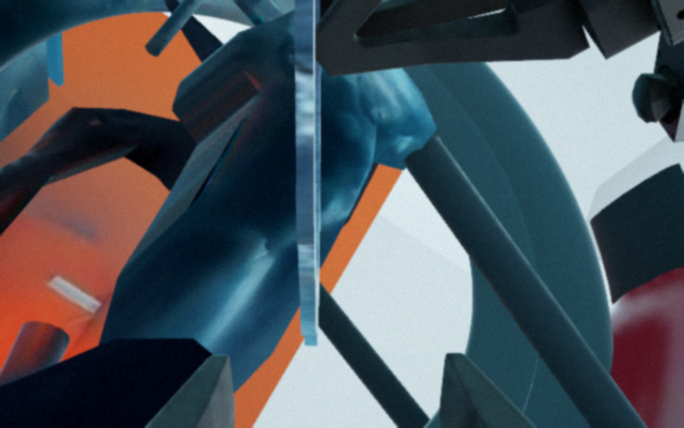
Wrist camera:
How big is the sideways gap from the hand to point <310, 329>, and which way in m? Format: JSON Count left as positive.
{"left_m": 0.005}

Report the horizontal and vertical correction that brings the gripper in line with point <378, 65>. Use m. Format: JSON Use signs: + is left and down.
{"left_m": -0.015, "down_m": -0.015}

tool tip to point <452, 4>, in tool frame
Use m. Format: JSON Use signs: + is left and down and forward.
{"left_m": -0.040, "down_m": -0.028, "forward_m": 0.143}

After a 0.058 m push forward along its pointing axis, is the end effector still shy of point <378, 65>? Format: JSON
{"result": true}

